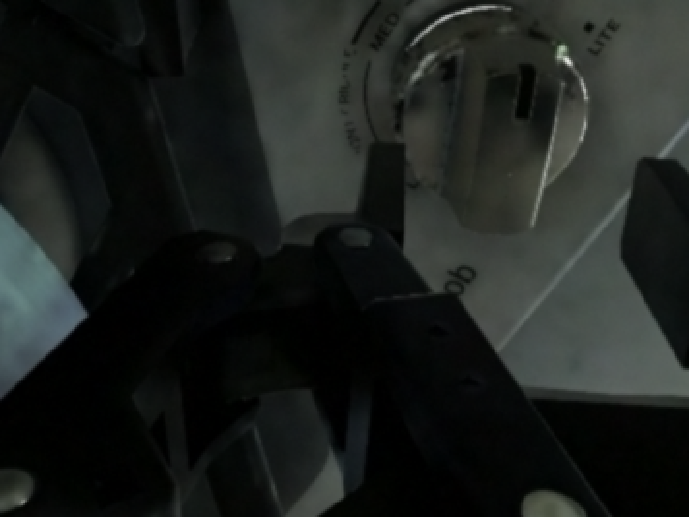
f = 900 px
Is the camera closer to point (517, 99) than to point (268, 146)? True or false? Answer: true
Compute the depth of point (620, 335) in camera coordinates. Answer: 25.9 centimeters
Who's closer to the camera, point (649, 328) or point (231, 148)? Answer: point (231, 148)
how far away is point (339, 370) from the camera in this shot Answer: 13.0 centimeters
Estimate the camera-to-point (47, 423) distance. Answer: 9.0 centimeters
